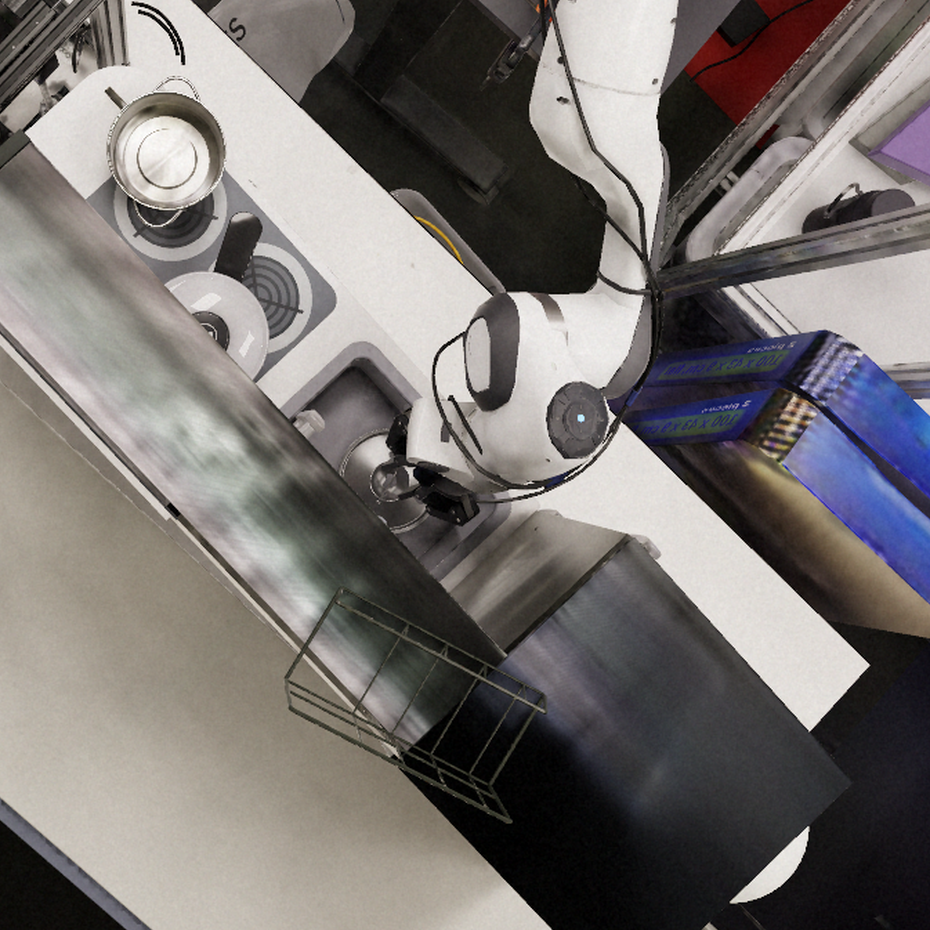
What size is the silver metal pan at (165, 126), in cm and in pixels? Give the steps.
Actual size ≈ 12.5 cm
Edge pixels: (134, 99), (199, 201)
Size in pixels = √((199 − 134)² + (201 − 99)²) = 121 px
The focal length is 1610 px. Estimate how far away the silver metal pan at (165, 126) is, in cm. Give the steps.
Depth = focal length × actual size / size in pixels = 1610 × 12.5 / 121 = 166.3 cm
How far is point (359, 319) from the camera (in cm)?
173.0
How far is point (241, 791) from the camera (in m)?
1.788
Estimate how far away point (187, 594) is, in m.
1.768
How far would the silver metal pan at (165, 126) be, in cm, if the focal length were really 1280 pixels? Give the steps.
Depth = focal length × actual size / size in pixels = 1280 × 12.5 / 121 = 132.2 cm
